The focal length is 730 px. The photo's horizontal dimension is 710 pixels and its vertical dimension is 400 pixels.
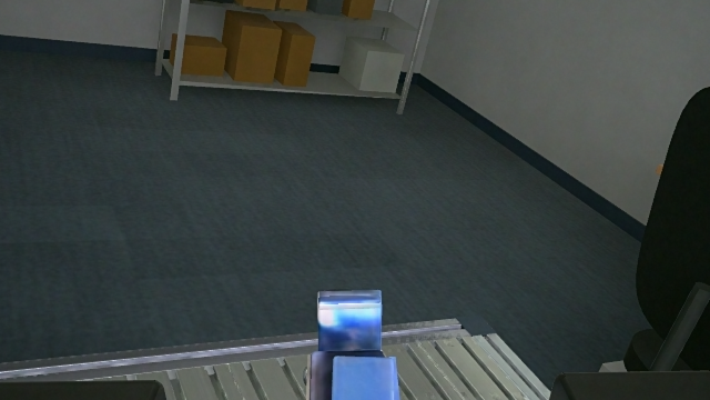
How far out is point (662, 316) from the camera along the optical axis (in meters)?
1.57

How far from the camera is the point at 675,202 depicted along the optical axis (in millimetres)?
1513

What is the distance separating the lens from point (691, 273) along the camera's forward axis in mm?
1479

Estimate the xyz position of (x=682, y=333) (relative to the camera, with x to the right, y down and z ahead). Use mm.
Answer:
(641, 261, 1432)

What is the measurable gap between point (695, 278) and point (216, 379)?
42.82 inches

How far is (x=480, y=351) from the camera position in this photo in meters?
0.90

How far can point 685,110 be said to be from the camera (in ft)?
4.82

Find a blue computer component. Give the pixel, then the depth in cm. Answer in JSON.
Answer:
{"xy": [334, 363], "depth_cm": 17.6}

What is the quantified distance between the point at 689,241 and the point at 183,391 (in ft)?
3.74

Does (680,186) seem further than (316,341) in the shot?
Yes

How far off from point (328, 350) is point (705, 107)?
141.9cm

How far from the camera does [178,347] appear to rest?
0.78 metres

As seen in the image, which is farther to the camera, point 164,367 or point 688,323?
point 688,323

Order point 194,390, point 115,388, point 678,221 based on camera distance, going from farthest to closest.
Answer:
1. point 678,221
2. point 194,390
3. point 115,388

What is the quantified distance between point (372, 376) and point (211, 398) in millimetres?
589

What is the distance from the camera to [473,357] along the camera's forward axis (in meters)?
0.90

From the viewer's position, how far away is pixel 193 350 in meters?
0.78

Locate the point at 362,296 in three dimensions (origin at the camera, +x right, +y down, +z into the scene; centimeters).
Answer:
(0.2, 2.5, 18.8)
